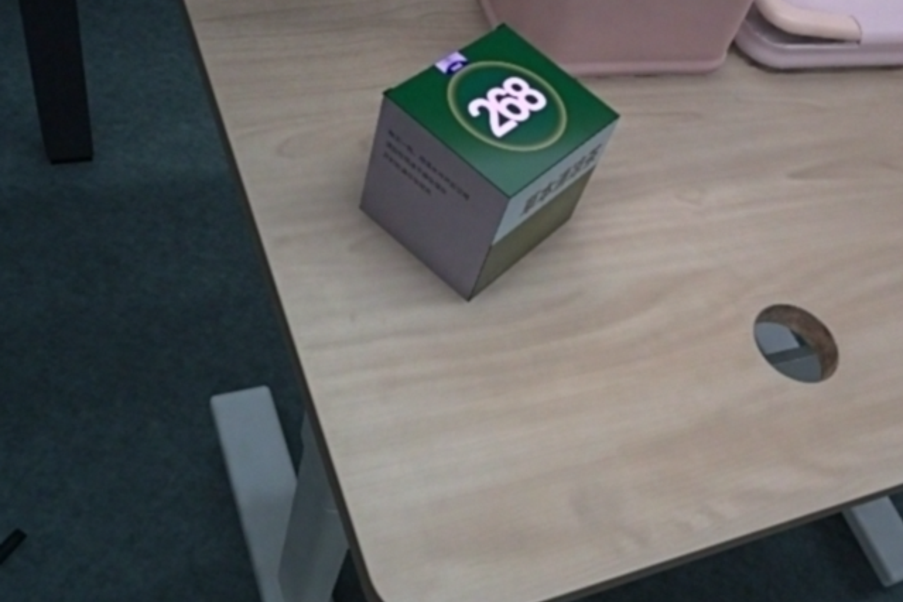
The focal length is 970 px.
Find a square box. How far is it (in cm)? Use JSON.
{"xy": [472, 123], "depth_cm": 41.2}
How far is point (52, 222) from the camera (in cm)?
110.3
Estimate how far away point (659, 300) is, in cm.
49.1
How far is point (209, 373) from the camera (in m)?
1.058
